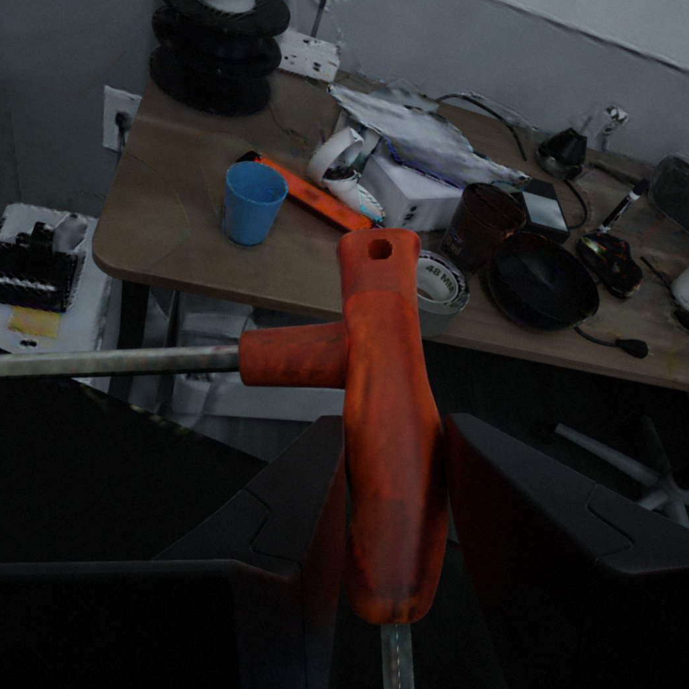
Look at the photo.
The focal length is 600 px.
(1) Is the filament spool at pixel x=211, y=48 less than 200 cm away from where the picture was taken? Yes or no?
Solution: Yes
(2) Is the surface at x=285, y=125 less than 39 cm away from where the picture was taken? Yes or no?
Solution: No
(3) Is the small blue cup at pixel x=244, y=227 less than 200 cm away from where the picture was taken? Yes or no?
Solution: Yes
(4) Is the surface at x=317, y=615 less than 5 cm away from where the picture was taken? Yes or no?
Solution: No
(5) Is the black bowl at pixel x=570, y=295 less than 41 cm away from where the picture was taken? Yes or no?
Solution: No
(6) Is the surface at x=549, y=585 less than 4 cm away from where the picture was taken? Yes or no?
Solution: No
